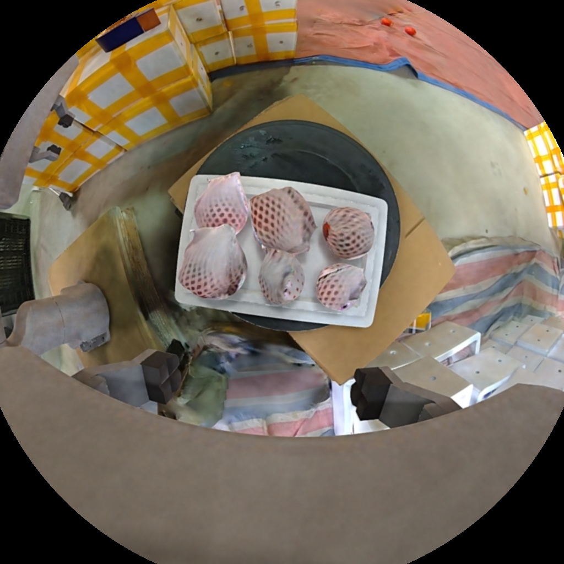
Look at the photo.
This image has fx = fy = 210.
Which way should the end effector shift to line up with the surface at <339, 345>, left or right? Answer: right
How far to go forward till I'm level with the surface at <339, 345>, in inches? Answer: about 11.1 in
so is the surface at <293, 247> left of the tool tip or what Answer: no
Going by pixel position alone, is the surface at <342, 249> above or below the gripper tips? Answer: above
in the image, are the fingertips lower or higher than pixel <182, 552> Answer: higher
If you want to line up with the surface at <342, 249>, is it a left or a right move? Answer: right
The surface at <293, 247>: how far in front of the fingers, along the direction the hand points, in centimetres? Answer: about 18.1 cm
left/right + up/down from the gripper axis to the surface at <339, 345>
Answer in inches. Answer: 4.5 in right, 4.2 in down
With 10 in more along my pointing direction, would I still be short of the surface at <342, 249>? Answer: no
